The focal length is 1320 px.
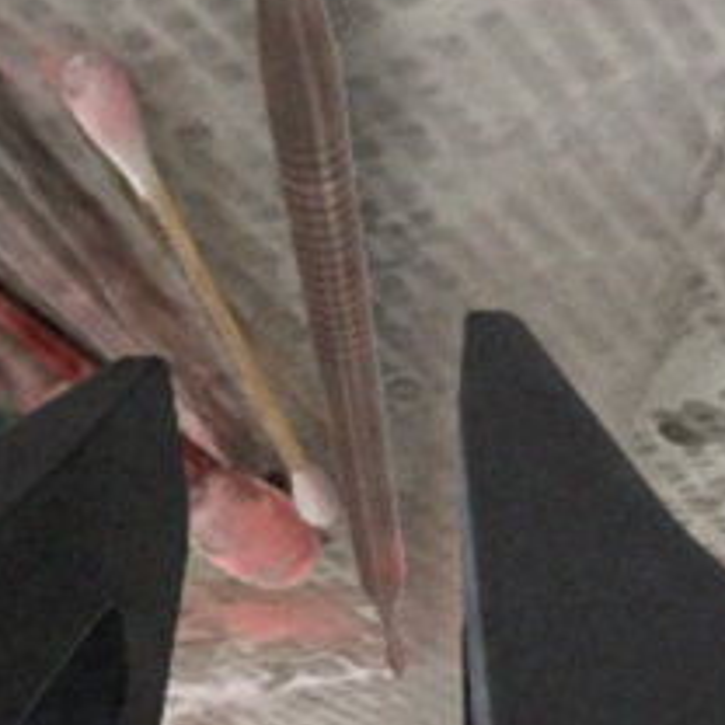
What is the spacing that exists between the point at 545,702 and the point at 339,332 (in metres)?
0.09

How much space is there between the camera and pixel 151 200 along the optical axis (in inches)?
4.42

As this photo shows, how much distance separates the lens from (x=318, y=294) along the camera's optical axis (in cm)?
11.8

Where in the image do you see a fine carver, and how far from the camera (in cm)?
[336, 298], 11.8 cm

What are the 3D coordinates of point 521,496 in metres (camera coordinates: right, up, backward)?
(0.006, -0.005, -0.049)

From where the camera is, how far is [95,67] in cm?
10.0

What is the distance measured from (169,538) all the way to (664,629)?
0.160 feet

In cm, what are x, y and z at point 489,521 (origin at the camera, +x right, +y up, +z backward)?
(0.4, -0.5, -4.7)

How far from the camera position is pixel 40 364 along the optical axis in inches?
5.16

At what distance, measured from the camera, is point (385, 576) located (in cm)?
16.6

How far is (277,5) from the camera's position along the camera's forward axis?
0.298 feet

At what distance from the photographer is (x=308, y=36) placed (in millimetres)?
93

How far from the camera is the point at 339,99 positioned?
10.0cm
